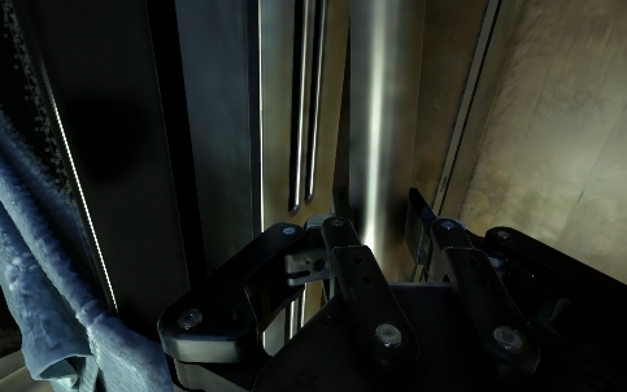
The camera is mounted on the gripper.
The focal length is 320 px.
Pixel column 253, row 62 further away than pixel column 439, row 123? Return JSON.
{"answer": false}
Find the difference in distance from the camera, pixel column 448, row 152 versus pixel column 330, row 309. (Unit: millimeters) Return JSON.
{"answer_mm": 498}
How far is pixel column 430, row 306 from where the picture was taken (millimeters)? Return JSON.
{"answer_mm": 88}
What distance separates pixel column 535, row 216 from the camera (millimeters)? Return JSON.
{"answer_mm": 852}
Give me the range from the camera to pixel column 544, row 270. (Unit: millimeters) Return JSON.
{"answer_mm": 103}
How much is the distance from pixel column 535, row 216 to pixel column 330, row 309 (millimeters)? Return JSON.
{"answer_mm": 960}
